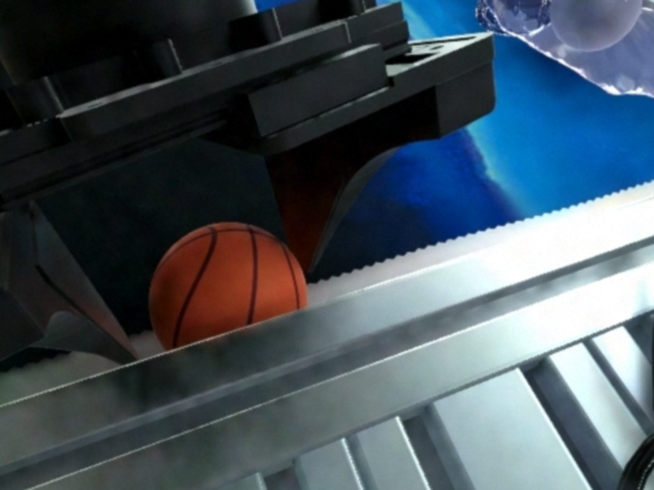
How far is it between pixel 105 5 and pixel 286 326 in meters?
0.094

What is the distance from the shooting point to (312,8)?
3.69 inches

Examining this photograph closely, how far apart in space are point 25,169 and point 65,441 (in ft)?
0.280

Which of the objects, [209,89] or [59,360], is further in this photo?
[59,360]

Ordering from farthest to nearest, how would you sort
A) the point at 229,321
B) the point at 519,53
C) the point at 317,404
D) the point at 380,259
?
the point at 519,53, the point at 380,259, the point at 229,321, the point at 317,404

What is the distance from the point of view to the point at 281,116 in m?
0.081

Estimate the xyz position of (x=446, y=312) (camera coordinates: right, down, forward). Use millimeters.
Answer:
(41, 23, 161)

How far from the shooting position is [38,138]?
0.225 feet

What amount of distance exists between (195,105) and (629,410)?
0.144 meters

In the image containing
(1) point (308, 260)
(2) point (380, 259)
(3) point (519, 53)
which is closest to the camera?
(1) point (308, 260)

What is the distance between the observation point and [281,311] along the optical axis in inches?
6.73

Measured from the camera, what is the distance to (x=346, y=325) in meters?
0.144

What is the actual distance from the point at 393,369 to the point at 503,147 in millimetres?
206

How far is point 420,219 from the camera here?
0.853ft

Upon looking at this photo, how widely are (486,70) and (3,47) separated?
0.324 ft

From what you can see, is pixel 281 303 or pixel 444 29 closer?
pixel 281 303

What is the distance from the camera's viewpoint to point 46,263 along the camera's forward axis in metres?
0.103

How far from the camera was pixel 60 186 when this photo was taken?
2.81 inches

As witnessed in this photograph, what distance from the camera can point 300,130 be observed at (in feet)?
0.271

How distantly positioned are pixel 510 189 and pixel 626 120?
0.113 metres

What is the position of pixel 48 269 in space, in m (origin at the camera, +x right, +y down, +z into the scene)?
(-0.060, 0.005, 0.101)

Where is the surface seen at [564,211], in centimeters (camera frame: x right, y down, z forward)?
(13.7, -1.9, 27.1)

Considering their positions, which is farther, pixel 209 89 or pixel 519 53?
pixel 519 53
